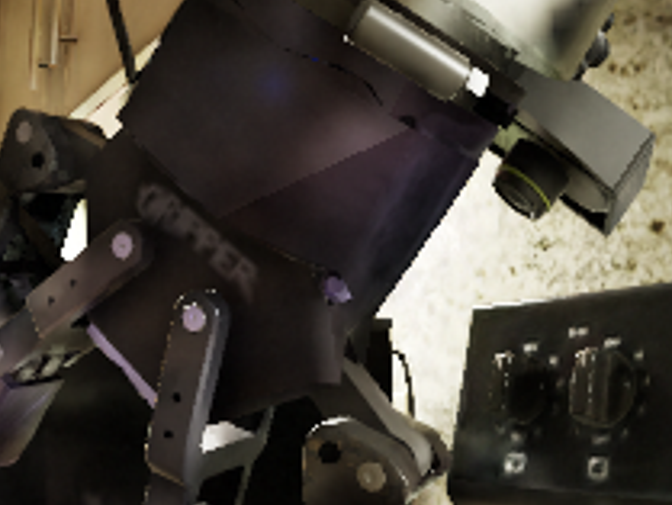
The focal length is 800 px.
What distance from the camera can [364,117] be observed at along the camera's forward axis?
0.138 metres

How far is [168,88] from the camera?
0.146 m

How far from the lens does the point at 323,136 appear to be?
138mm

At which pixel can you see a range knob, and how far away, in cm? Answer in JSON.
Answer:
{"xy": [512, 374], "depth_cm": 55.6}

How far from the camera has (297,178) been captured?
0.459ft

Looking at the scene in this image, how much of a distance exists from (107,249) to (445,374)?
651 mm

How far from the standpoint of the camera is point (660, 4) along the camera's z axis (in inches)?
23.42

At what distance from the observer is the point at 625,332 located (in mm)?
515

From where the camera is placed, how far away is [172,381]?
16.7 centimetres

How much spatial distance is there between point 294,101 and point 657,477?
420 millimetres

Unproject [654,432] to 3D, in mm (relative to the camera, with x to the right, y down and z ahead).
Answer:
(203, 113, 473)

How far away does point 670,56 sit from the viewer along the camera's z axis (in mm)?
590

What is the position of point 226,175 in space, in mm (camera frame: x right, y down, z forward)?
(-19, -14, 140)
